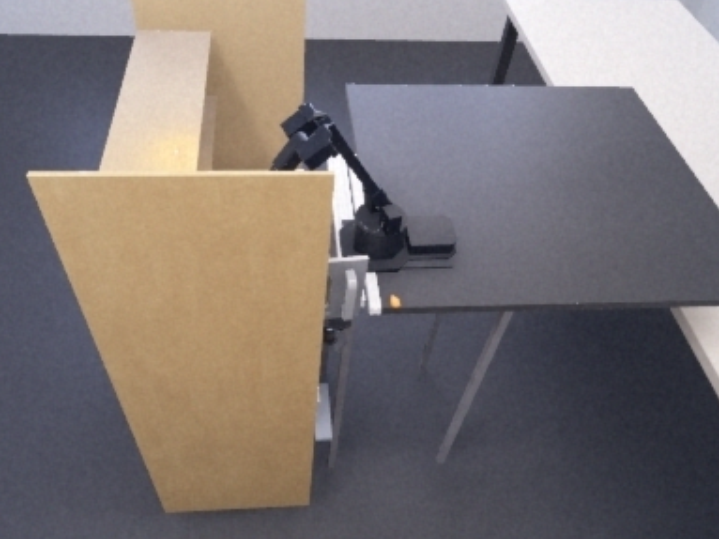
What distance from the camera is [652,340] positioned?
7.469 feet

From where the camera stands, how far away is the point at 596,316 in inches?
91.72

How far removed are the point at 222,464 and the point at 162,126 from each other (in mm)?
801

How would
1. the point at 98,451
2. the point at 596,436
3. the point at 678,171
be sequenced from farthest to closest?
the point at 596,436 > the point at 98,451 > the point at 678,171

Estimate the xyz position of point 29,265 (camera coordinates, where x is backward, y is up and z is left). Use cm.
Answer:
(-223.5, 1.4, 124.8)

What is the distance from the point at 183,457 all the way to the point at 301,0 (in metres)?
1.098

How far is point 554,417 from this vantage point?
2.022m

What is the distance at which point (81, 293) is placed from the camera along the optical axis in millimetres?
938

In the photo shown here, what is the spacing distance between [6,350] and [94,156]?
1.043m

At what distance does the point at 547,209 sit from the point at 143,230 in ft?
2.918

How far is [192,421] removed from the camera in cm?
127.7

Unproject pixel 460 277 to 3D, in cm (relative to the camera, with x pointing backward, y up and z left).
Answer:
(-121.0, -1.5, -19.8)

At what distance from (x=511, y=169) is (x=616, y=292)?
0.390 metres

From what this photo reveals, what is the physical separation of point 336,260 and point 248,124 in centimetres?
79.1

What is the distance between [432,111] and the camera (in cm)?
158.5

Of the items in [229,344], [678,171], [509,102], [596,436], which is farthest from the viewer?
[596,436]

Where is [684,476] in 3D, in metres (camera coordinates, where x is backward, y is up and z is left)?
(-1.929, -0.640, -1.003)

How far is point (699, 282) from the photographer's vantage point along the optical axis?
1.260 meters

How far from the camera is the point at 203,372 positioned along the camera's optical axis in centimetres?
114.1

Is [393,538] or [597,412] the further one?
[597,412]

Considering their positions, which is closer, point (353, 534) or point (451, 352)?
point (353, 534)

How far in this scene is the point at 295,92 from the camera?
5.233 feet

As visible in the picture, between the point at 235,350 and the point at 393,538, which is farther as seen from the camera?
the point at 393,538
